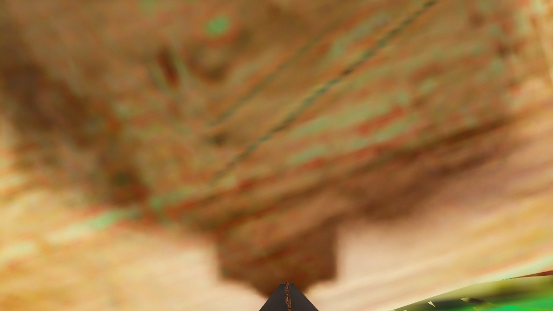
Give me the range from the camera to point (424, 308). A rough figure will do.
13 cm
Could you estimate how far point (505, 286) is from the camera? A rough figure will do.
13 cm
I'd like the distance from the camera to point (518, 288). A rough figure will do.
13 cm
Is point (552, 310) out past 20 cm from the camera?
No
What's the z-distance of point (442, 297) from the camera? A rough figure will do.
13 cm
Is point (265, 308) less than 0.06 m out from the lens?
No
